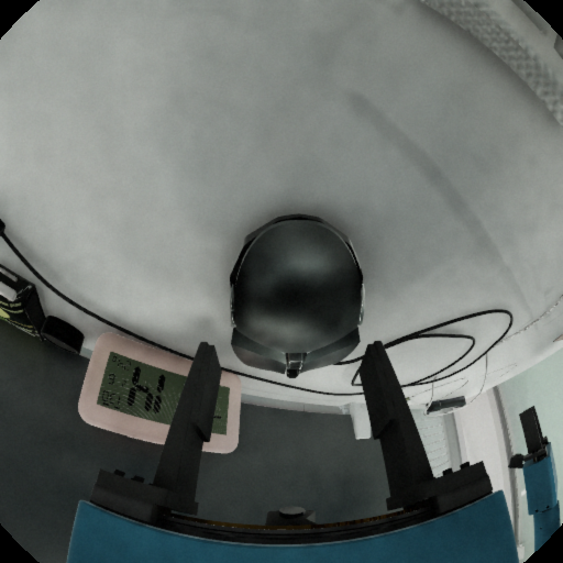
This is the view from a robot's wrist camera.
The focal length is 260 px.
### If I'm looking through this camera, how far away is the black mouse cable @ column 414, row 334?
It's roughly 17.2 cm from the lens.

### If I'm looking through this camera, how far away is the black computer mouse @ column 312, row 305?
It's roughly 9.5 cm from the lens.

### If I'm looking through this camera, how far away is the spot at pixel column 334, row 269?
It's roughly 9.2 cm from the lens.

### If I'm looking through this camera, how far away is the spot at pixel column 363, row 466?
It's roughly 28.9 cm from the lens.

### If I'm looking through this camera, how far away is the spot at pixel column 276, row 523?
It's roughly 7.5 cm from the lens.

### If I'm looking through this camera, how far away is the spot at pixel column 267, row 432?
It's roughly 25.6 cm from the lens.

